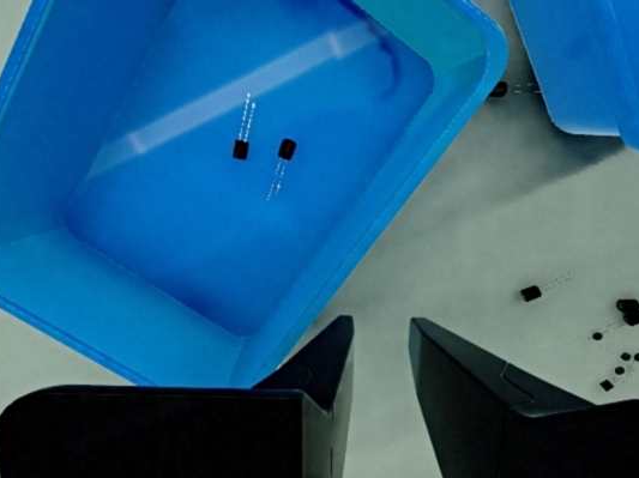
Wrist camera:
Which way is the point at (61, 219), left or right of the gripper jaws? left
Which way is the point at (404, 91), left or right of the gripper jaws? right
How far should I advance the hand so its fingertips are level with the point at (61, 219)? 7.2 centimetres
what is distance of the point at (404, 91) to the camera 16.0 centimetres
